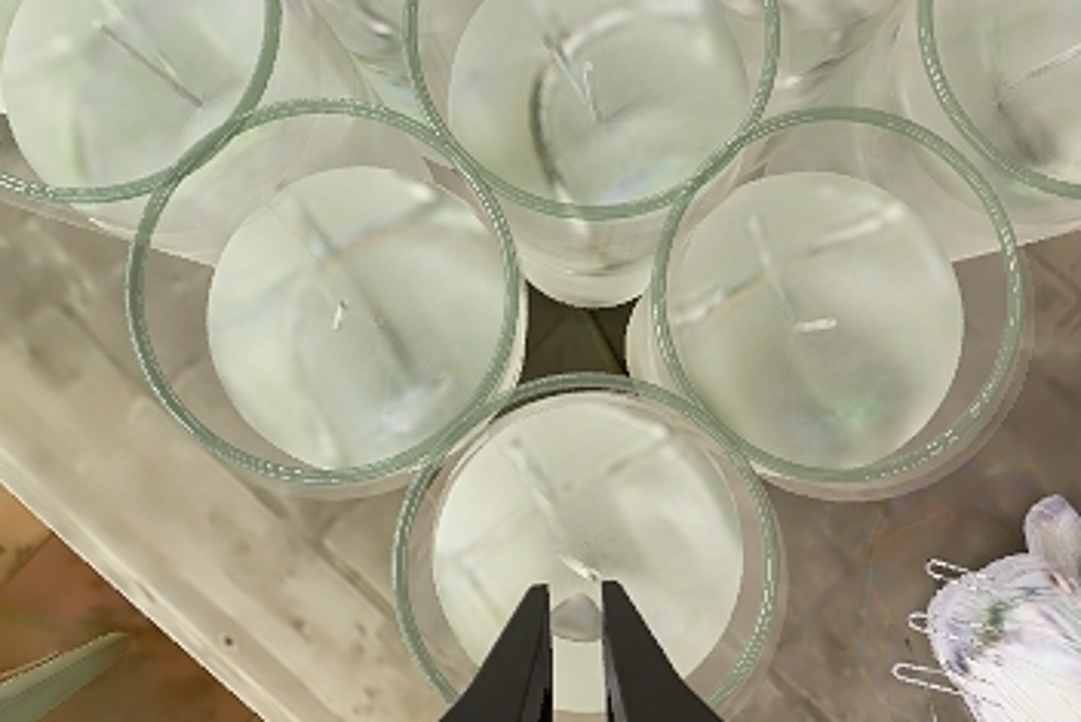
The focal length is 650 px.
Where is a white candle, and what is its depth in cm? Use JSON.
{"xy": [247, 361], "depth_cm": 15.5}
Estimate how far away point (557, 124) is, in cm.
16.7
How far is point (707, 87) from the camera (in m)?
0.161
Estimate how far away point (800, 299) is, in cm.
16.7
